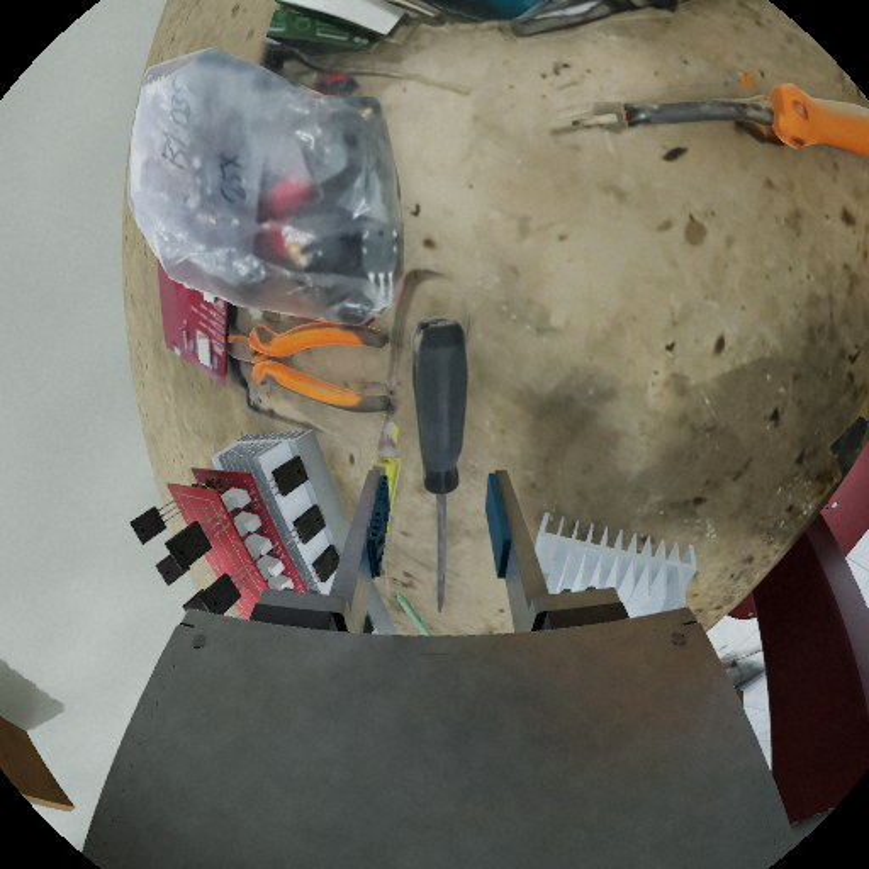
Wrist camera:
fingertip proximity the orange pliers @ <323, 335> or the black handled screwdriver @ <435, 438>: black handled screwdriver
lateral move to align with the surface at <248, 564> (meters; use signs: + is right): -0.134
left or right from the fingertips to the surface at <369, 311>: left
the surface at <326, 28> left-right offset from the jaws (meters; use signs: + is right): -0.064
wrist frame vert delta from the gripper's centerline to the surface at <326, 28> (meters; use signs: + is up): 0.261
distance camera to the surface at <369, 311> (meters): 0.200
tool-frame up/down offset to the surface at <248, 564> (meters; count up as positive): -0.085
wrist-cam vertical offset from the gripper's centerline to the surface at <369, 311> (meters; use signs: + is up): 0.075
